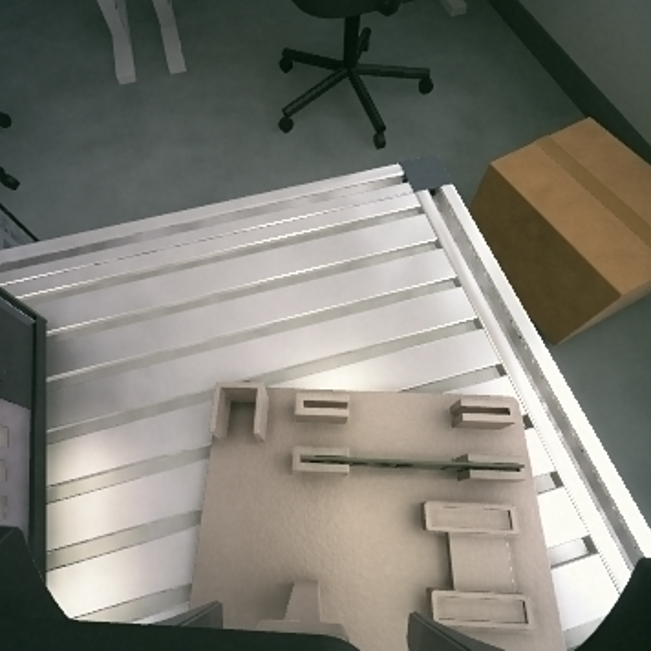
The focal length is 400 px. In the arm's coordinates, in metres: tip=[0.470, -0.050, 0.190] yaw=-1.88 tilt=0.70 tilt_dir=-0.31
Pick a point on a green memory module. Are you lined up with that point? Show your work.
Green memory module: pixel (381, 461)
Spot straight below the gripper: (314, 572)
Offset right in the picture ≈ 0.038 m
Offset up in the picture ≈ 0.062 m
Picture right, in the arm's axes = (cos(yaw), sin(yaw)) = (cos(-1.88), sin(-1.88)) = (-0.304, -0.953)
Picture up, in the arm's axes = (-sin(yaw), cos(yaw)) = (0.953, -0.304)
Move = offset right × picture right + offset up × picture up = 0.038 × (-0.304, -0.953) + 0.062 × (0.953, -0.304) = (0.048, -0.055) m
Goal = tip + move = (0.470, -0.050) + (0.048, -0.055) = (0.518, -0.105) m
Length of the move = √(0.048² + (-0.055)²) = 0.073 m
Lined up (within 0.02 m)? 0.073 ≥ 0.02, so no
